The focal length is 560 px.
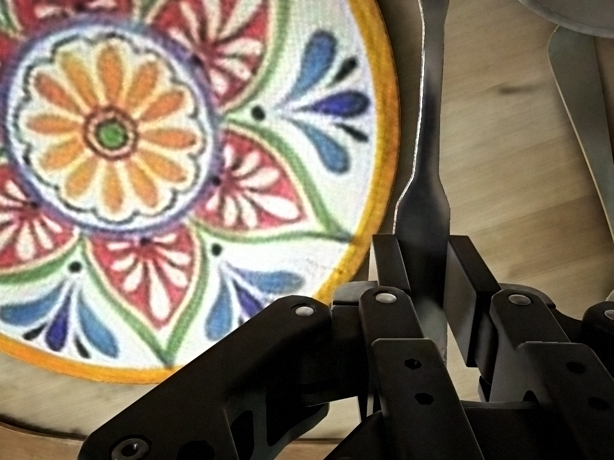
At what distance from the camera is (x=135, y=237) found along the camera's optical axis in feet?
0.922

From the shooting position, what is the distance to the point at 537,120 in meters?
0.260

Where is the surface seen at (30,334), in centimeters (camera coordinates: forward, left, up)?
(29.2, 14.5, -5.5)

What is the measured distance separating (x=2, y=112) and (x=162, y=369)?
0.149 meters

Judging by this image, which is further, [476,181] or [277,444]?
[476,181]

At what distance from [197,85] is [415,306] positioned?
0.148 meters

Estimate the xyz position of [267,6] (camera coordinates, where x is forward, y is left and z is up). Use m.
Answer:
(0.233, 0.017, 0.093)

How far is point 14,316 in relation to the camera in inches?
11.38

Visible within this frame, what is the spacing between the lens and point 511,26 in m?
0.245

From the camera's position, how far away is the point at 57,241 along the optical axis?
28.3cm

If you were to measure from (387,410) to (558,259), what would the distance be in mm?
232

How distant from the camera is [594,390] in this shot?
88 millimetres

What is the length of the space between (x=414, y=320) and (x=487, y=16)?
0.592ft

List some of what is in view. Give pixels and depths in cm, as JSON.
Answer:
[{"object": "metal fork", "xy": [575, 61], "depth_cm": 24.8}]

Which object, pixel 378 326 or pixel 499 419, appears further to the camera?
pixel 378 326

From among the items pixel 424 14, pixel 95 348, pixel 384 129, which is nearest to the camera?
pixel 424 14

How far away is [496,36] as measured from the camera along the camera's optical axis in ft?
0.811

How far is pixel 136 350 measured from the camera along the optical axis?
0.965 ft
